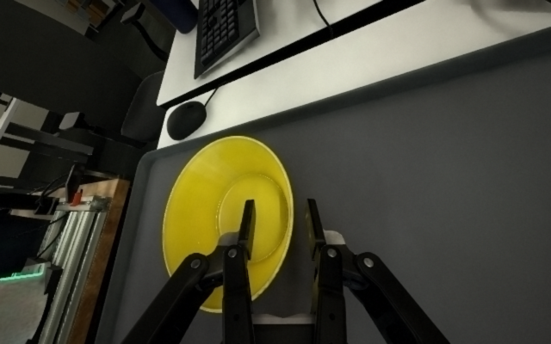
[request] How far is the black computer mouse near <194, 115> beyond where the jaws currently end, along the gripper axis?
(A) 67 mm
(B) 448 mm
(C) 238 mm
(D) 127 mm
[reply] C
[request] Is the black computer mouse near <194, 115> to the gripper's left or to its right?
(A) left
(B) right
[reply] A
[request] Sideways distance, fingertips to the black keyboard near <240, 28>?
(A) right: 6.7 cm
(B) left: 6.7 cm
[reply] B
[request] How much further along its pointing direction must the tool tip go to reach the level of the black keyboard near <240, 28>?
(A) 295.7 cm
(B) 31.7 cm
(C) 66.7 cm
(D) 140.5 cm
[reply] B
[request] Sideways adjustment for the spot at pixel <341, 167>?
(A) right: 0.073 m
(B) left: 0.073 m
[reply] A
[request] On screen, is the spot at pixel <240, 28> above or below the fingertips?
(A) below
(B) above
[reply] B
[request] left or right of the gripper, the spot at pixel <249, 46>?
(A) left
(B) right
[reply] A
